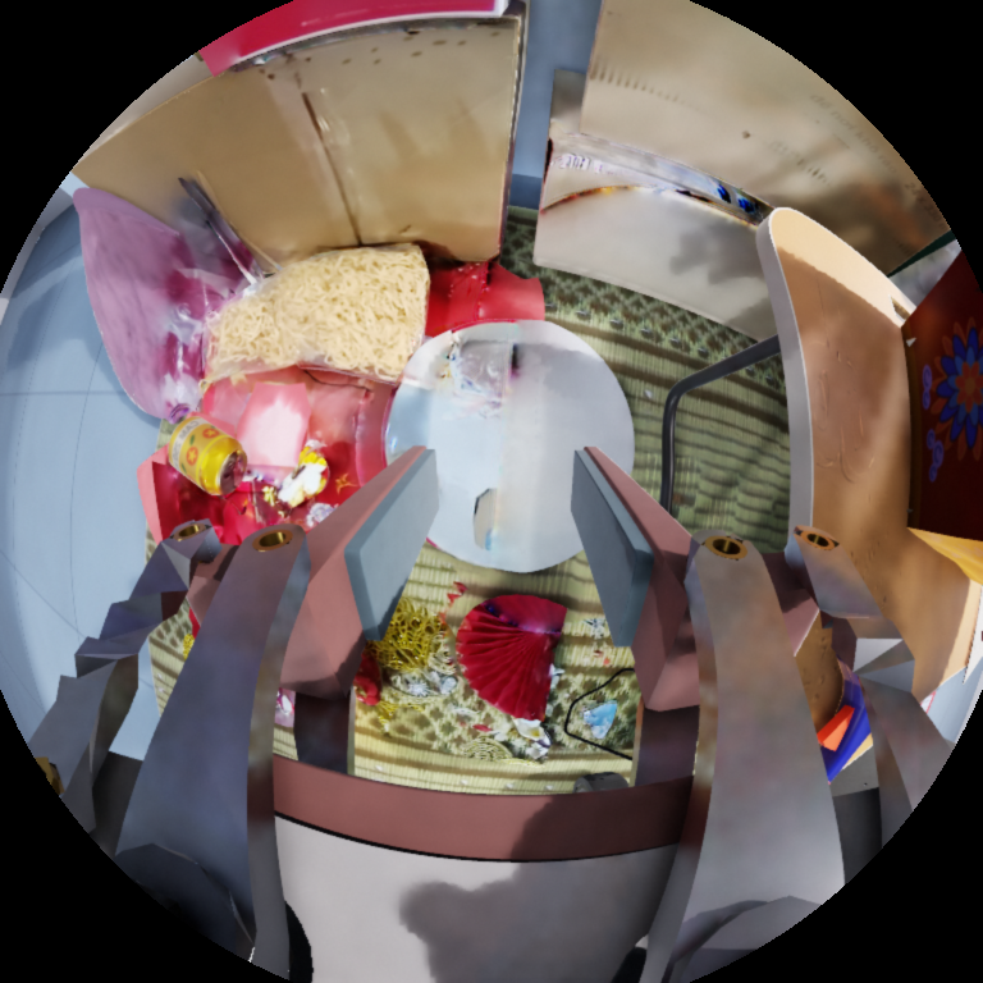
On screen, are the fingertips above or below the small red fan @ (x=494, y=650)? above
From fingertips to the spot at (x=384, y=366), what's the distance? 29.1 cm
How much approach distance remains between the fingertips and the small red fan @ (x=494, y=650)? 17.3 cm
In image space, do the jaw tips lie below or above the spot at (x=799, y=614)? above
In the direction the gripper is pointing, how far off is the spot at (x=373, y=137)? 18.1 cm
